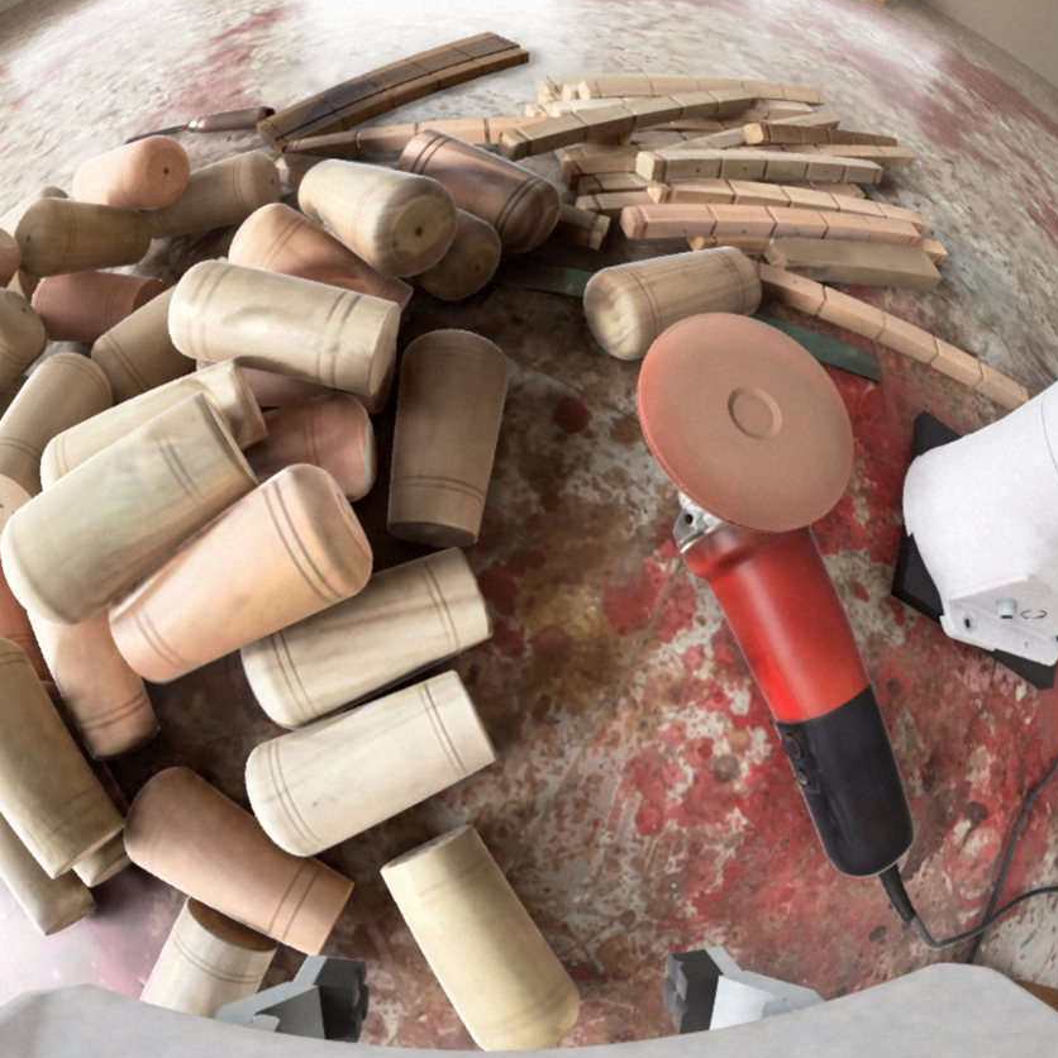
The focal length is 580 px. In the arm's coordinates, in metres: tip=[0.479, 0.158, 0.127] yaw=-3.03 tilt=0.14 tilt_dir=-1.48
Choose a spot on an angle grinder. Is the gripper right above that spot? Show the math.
Angle grinder: at (782, 439)
Going straight down, the gripper lands at: (498, 843)
Gap right in the picture ≈ 0.145 m
Gap up in the picture ≈ 0.207 m
Picture right, in the arm's axes = (cos(yaw), sin(yaw)) = (cos(-3.03), sin(-3.03)) = (-0.994, -0.111)
Picture up, in the arm's axes = (-sin(yaw), cos(yaw)) = (0.111, -0.994)
Move = gap right * picture right + gap up * picture up = 0.145 * (-0.994, -0.111) + 0.207 * (0.111, -0.994) = (-0.121, -0.222) m
New position = tip + move = (0.479, 0.158) + (-0.121, -0.222) = (0.358, -0.064) m
Length of the move = sqrt((-0.121)^2 + (-0.222)^2) = 0.253 m
Lined up (within 0.02 m)? 0.253 >= 0.02, so no
